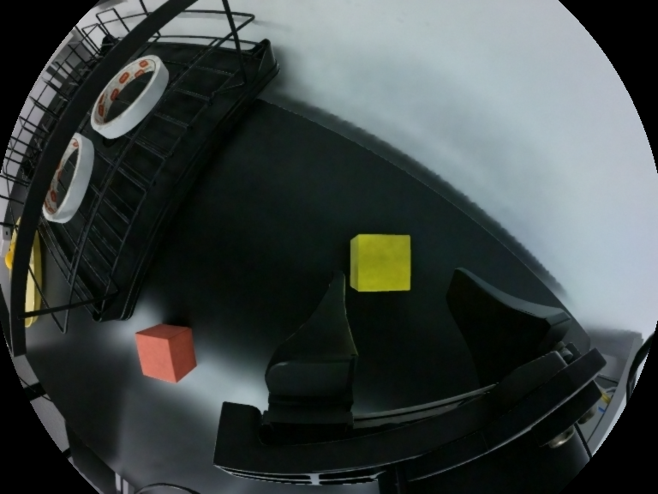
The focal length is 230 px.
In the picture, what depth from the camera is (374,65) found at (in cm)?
15.1

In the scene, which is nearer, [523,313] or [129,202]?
[523,313]

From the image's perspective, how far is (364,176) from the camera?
177 mm

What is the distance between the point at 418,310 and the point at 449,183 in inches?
6.78

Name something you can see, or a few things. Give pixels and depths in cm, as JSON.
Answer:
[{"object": "red-orange cube", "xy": [155, 342], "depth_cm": 12.3}, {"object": "black dish rack", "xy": [188, 132], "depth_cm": 16.2}, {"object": "yellow cube", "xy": [371, 259], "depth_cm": 13.8}]

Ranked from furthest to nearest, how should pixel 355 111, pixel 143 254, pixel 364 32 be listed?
pixel 355 111, pixel 143 254, pixel 364 32

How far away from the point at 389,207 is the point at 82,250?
225 millimetres

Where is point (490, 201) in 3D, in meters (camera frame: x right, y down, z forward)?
(0.195, -0.054, 0.230)

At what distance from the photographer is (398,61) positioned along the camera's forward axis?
135 millimetres

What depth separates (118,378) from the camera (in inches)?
5.87

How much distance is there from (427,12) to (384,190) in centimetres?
14.0

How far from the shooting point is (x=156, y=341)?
124mm

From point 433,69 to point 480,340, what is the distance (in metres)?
0.181

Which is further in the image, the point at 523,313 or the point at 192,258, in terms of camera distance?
the point at 192,258

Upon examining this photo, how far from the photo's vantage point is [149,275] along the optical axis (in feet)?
0.529

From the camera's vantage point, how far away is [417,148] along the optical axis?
231mm

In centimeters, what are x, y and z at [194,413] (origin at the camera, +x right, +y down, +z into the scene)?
(-12.8, 15.8, 15.3)

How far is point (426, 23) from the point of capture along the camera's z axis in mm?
91
